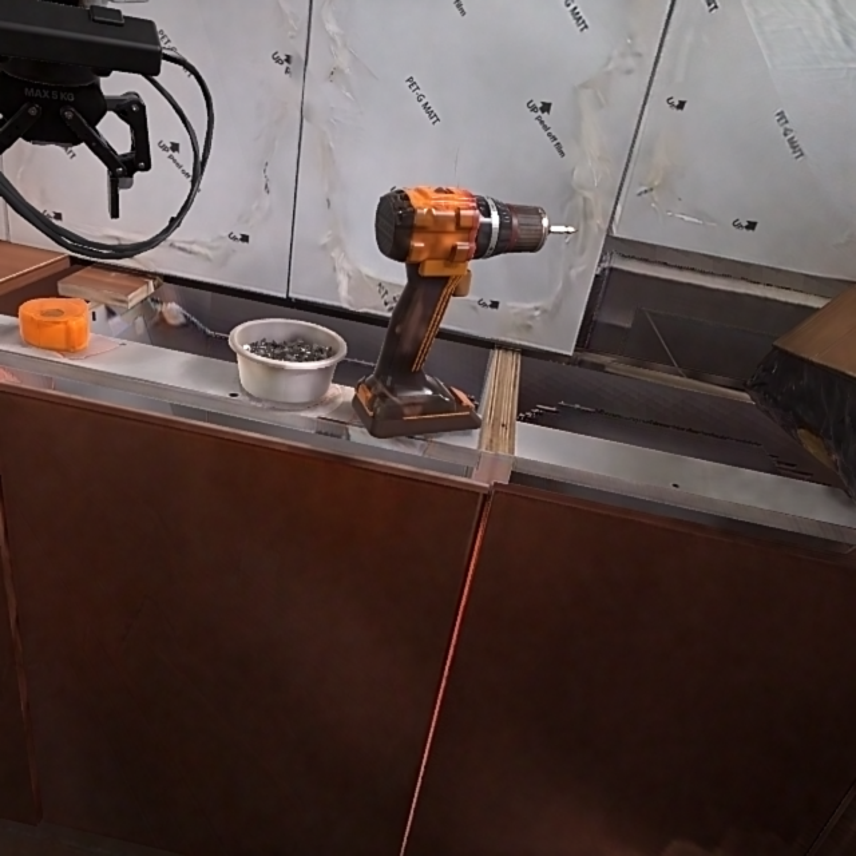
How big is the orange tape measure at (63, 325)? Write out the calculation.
Physical size ≈ 6.5 cm
Endpoints: (20, 325), (89, 325)
Size in pixels = 89 − 20 = 69 px
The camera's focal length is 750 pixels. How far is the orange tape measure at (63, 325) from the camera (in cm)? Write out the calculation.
Distance from the camera = focal length × physical size ÷ size in pixels = 750 × 6.5 ÷ 69 = 70.7 cm
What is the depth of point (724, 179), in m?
0.825
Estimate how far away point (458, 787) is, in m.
0.913
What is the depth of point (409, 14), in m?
0.789
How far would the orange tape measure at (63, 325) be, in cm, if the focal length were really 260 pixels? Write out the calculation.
Distance from the camera = focal length × physical size ÷ size in pixels = 260 × 6.5 ÷ 69 = 24.5 cm
